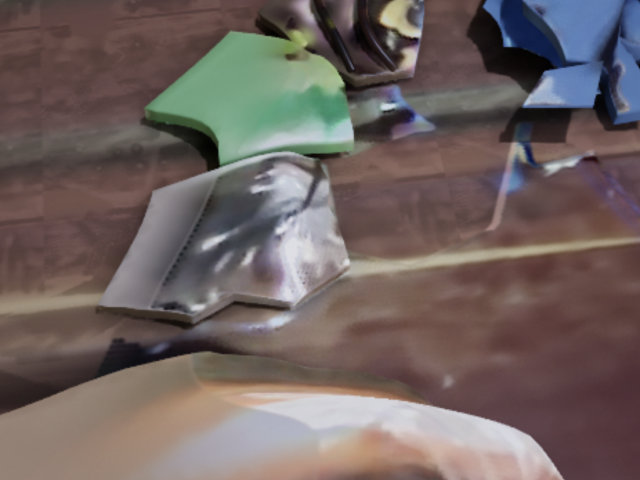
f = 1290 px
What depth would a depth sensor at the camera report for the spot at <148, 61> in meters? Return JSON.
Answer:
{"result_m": 0.793}
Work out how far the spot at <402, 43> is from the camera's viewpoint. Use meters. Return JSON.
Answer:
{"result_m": 0.786}
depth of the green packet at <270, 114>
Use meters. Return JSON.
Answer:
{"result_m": 0.739}
